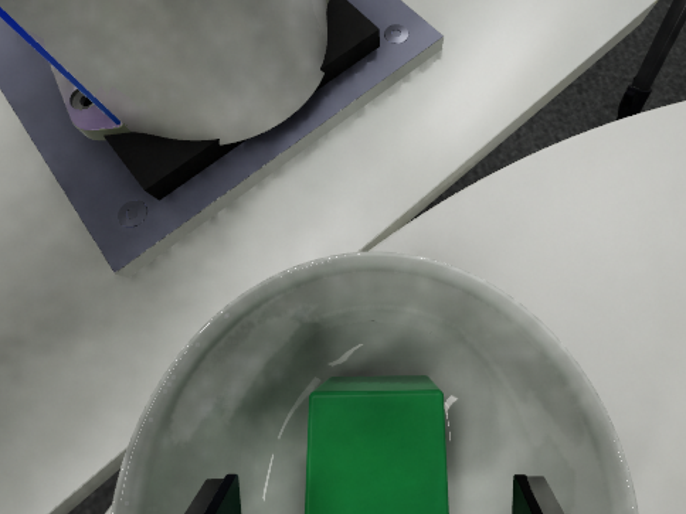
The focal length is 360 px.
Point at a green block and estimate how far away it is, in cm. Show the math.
Position in the image: (360, 452)
Edge pixels: (306, 463), (446, 460)
Size in pixels = sqrt((446 - 306)^2 + (463 - 460)^2) = 140 px
Actual size ≈ 4.9 cm
Depth = focal length * actual size / size in pixels = 360 * 4.9 / 140 = 12.6 cm
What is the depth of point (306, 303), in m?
0.15
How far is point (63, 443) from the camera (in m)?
0.18
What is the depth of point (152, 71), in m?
0.17
